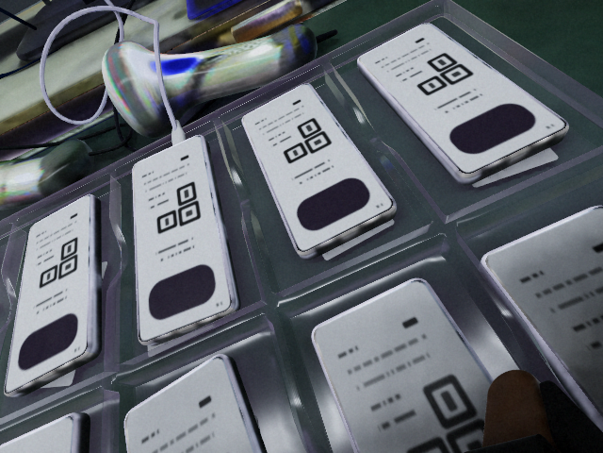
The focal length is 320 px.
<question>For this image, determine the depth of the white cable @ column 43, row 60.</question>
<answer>29.3 cm</answer>
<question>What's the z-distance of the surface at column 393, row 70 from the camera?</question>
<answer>22.5 cm</answer>
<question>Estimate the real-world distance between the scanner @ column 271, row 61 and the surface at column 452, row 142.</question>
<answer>15.0 cm</answer>
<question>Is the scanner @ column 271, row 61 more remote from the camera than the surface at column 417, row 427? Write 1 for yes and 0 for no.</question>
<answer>1</answer>
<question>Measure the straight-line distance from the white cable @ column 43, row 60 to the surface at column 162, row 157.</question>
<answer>17.8 cm</answer>
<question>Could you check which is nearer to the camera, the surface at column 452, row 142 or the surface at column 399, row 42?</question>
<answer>The surface at column 452, row 142</answer>
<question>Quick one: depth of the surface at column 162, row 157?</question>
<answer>23.7 cm</answer>
